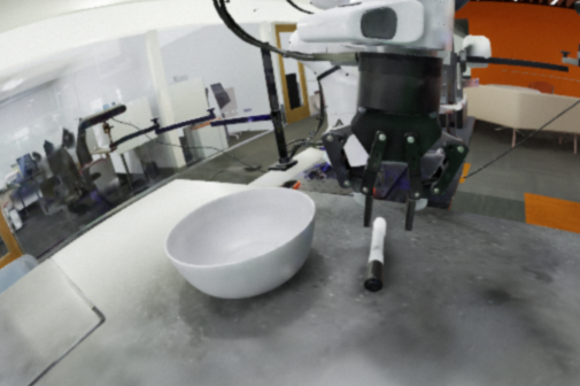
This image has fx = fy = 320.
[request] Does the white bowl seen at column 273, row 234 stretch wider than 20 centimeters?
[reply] no
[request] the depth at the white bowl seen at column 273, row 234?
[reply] 40.8 centimeters
